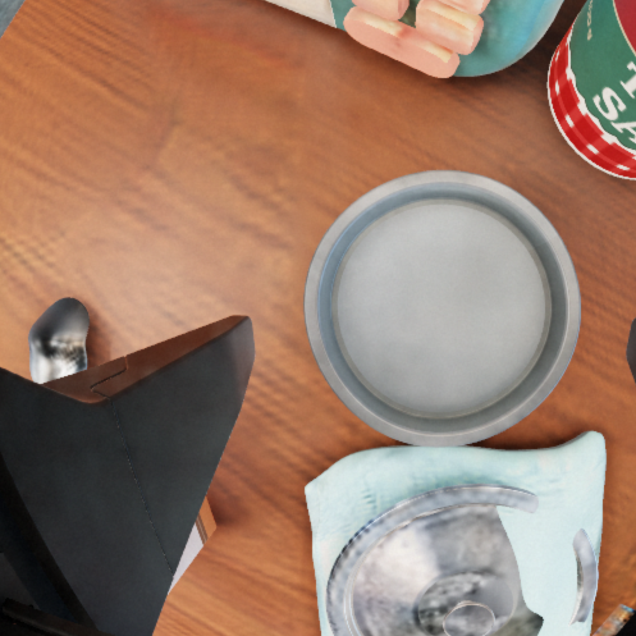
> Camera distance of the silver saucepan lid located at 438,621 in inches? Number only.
6.3
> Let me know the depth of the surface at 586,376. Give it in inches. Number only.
6.4
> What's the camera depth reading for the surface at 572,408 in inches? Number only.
6.5
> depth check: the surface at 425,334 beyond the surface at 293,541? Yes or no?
No
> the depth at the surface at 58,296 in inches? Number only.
7.5
